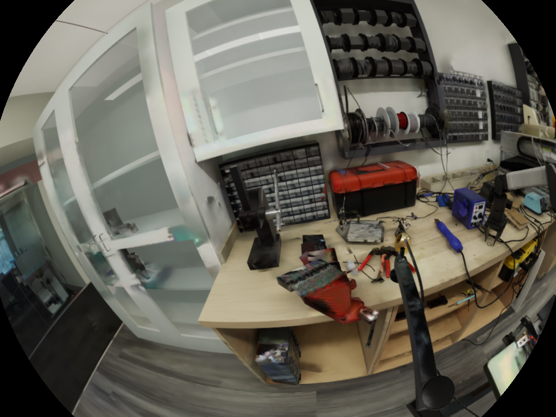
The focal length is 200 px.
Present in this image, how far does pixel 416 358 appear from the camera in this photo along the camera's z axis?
13.5 centimetres

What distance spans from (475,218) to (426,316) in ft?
1.561

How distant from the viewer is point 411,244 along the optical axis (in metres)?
0.664

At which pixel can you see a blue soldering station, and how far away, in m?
(466, 198), 0.594 m

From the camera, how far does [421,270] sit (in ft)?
1.755

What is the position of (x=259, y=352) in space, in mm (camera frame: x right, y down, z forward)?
(-89, 706, 806)

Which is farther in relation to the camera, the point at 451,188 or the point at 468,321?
the point at 451,188

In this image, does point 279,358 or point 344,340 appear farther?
point 344,340

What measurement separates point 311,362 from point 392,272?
3.620ft

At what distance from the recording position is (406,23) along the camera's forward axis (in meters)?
0.591

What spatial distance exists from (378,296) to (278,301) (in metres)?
0.313

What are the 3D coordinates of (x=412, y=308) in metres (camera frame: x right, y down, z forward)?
(0.168, 0.125, 0.190)

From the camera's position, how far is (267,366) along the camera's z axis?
774 millimetres

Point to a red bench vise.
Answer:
(333, 284)

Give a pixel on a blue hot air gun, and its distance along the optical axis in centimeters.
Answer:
[446, 232], 60.5 centimeters

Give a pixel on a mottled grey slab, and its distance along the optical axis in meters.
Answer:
(371,232), 0.759 meters

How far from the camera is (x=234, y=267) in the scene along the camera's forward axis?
0.819 meters

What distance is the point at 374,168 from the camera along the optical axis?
933mm

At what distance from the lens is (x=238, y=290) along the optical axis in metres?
0.687

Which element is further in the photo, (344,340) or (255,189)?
(344,340)

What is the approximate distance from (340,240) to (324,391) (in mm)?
1015
